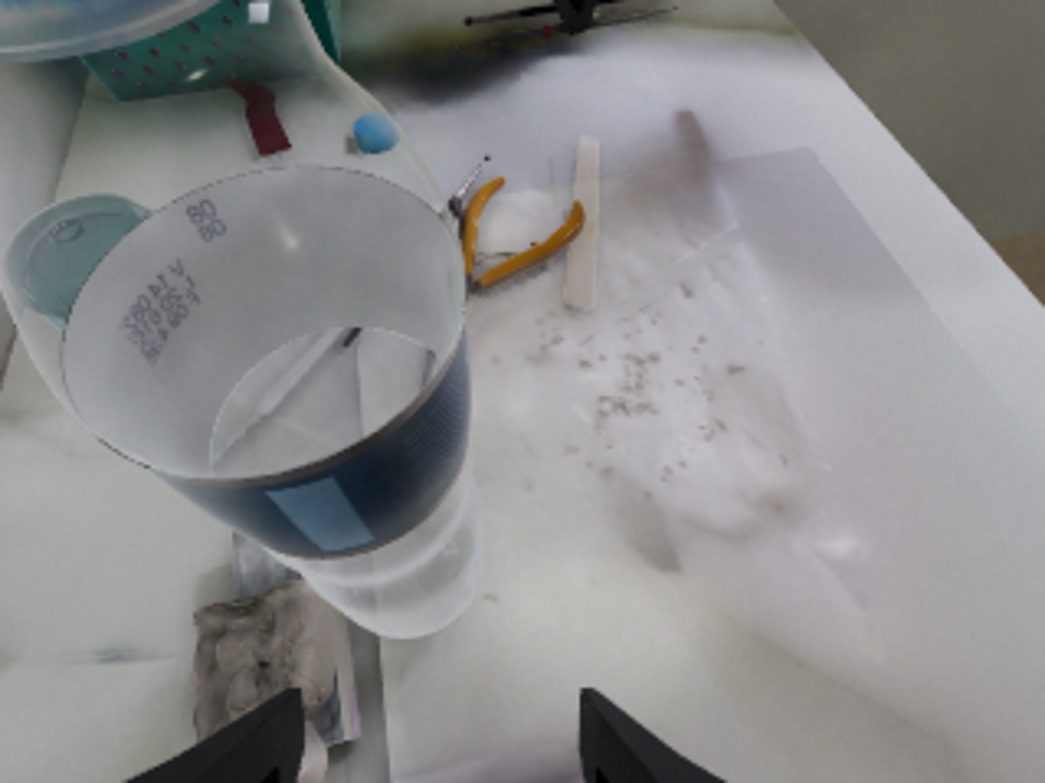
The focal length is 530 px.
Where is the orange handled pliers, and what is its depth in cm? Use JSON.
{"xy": [538, 253], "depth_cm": 29.7}
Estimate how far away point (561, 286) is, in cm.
29.8
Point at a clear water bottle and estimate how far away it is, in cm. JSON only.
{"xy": [191, 106], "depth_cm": 4.4}
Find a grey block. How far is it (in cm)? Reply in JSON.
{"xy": [345, 719], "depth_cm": 18.7}
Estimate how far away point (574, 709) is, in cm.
20.2
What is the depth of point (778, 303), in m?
0.285
